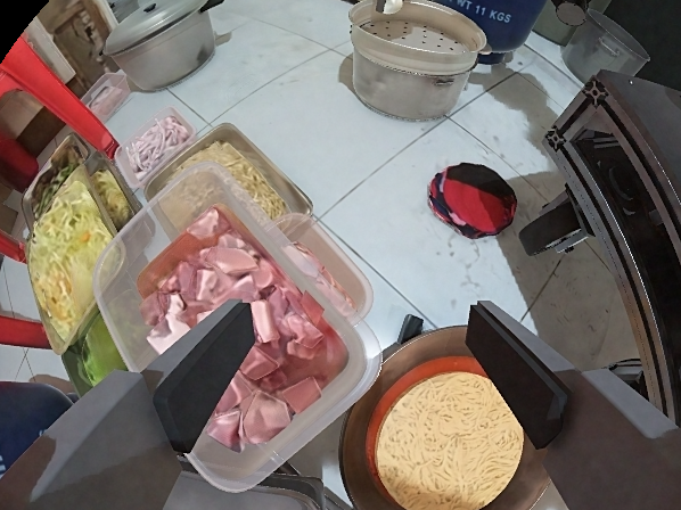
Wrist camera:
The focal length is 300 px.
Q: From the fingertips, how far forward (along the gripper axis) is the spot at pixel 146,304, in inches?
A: 10.0 inches
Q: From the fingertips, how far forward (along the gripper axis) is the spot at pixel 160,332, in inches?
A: 8.7 inches
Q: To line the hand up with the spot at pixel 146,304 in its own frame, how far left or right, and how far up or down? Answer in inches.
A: left 11.5 inches, down 3.2 inches
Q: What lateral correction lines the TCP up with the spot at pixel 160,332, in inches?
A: left 9.9 inches
